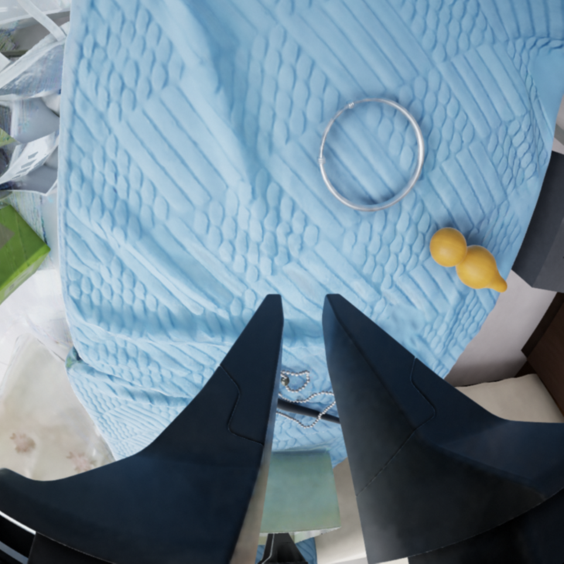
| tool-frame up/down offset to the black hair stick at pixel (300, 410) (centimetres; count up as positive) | -18.9 |
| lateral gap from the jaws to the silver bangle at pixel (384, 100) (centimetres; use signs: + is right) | 5.4 |
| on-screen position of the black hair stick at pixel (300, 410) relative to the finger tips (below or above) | below |
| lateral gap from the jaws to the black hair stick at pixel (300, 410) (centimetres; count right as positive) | 2.3 |
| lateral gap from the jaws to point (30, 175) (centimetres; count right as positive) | -35.3 |
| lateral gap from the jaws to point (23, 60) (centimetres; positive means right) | -27.6 |
